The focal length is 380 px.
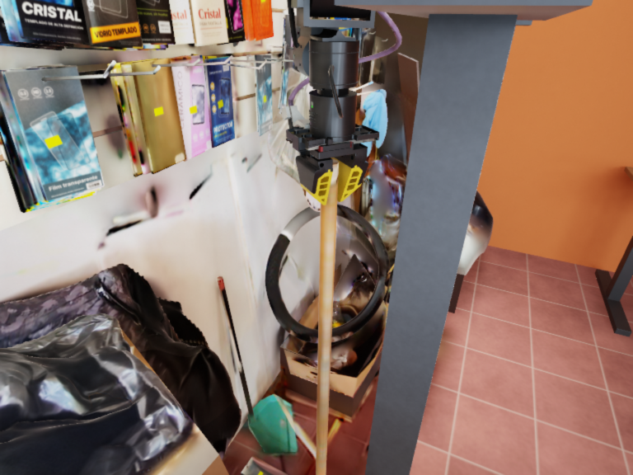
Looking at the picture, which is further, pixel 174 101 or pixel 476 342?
pixel 476 342

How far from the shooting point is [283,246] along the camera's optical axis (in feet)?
4.72

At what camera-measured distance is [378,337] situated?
5.733ft

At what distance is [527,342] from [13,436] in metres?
2.19

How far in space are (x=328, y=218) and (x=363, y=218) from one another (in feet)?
3.84

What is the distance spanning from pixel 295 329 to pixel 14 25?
1146 millimetres

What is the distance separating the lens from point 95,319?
1.823ft

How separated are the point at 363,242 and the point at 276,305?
26.85 inches

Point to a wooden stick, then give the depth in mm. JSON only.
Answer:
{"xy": [325, 230], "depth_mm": 550}

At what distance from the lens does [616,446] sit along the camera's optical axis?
1.53m

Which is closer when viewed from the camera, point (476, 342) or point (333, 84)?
point (333, 84)

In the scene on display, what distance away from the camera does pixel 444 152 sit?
22.6 centimetres

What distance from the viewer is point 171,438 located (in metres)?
0.41

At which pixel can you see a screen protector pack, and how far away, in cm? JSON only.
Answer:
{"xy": [77, 172], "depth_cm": 57.3}

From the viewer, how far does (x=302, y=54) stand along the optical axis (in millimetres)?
470

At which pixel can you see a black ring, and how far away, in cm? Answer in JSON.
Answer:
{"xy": [284, 237], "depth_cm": 145.8}

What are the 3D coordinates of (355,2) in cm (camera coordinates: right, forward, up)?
(1.4, 13.6, 8.3)

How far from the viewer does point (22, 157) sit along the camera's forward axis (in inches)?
20.39

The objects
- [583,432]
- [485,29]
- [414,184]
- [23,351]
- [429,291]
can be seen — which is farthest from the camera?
[583,432]

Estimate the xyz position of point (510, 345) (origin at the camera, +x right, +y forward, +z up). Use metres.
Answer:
(1.012, 2.003, -0.561)
